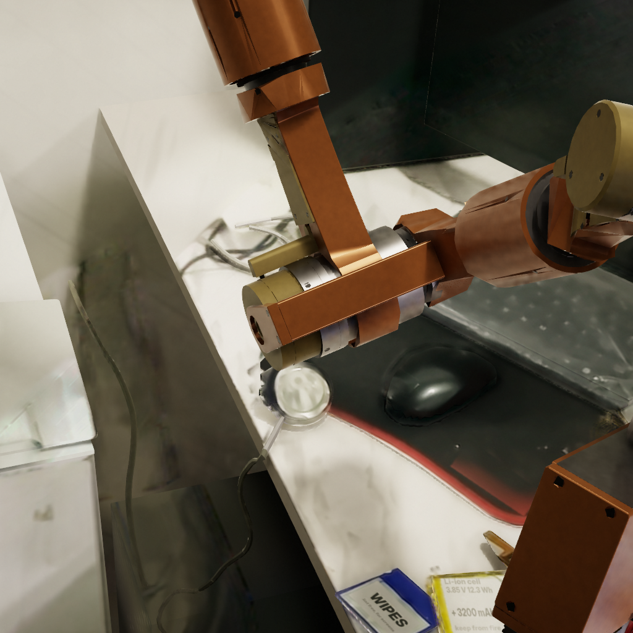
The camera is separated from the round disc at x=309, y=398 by 108.9 cm.
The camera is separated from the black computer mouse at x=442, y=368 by 112.5 cm.
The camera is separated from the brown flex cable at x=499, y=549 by 97.7 cm.
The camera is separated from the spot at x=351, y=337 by 89.8 cm.
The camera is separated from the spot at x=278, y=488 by 105.9 cm.
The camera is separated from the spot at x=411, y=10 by 133.6 cm.
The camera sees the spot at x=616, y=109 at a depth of 58.0 cm.
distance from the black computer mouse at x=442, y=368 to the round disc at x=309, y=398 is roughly 11.4 cm
